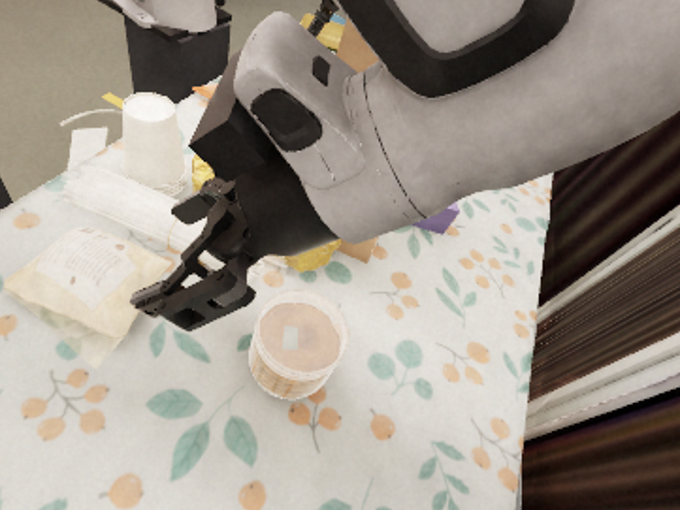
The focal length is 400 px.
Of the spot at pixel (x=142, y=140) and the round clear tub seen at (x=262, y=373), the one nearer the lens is the round clear tub seen at (x=262, y=373).
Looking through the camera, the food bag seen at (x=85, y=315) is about 13.4 inches away.
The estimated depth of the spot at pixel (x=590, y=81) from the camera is 6.1 inches.
